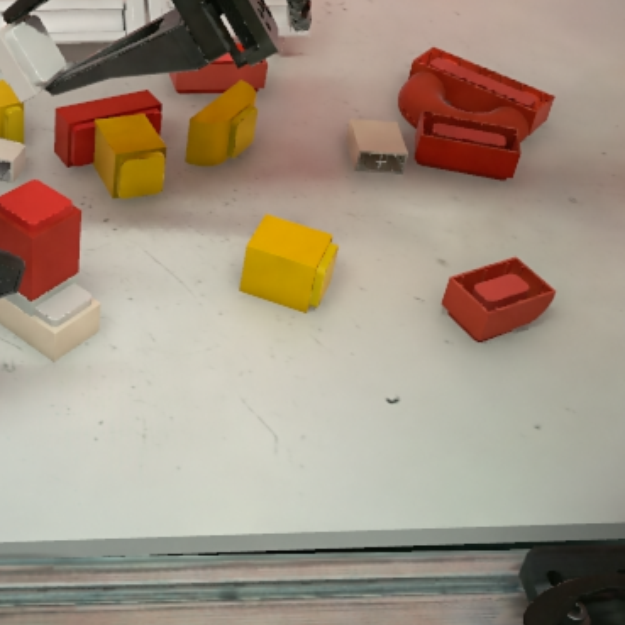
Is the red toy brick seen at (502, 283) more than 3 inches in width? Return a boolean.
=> false
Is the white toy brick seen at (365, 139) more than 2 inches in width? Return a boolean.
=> false
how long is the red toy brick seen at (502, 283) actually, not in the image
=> 2.1 inches
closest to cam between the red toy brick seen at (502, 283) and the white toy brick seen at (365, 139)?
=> the red toy brick
